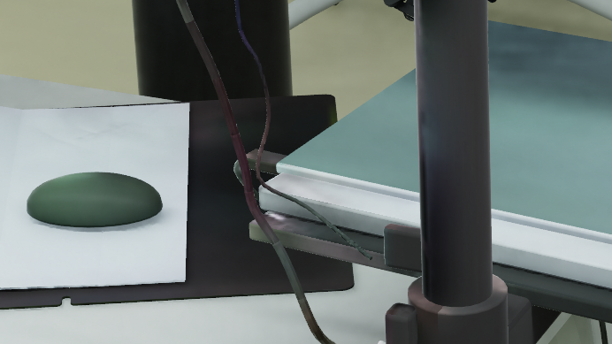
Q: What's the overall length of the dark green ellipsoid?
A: 0.09 meters
